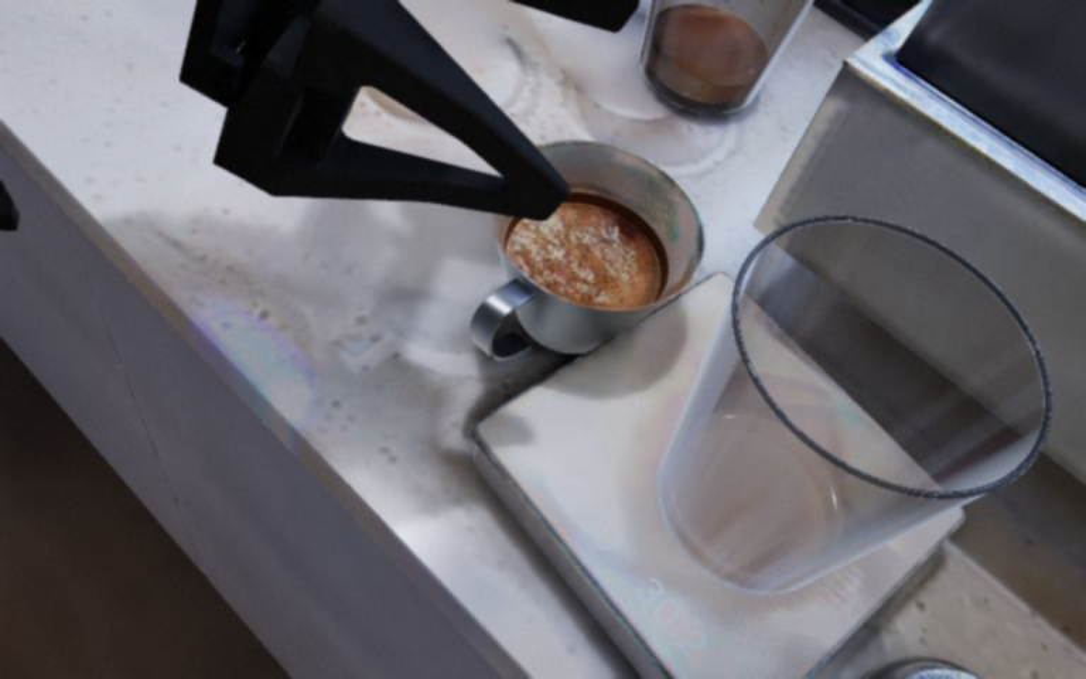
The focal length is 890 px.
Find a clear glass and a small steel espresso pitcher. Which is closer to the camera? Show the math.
Clear glass: at (857, 451), depth ≈ 27.5 cm
Small steel espresso pitcher: at (605, 260), depth ≈ 31.7 cm
Compare the depths: 27.5 < 31.7
Closer: clear glass
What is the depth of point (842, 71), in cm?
26.8
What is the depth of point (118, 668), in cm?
102.5
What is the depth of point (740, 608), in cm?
26.5
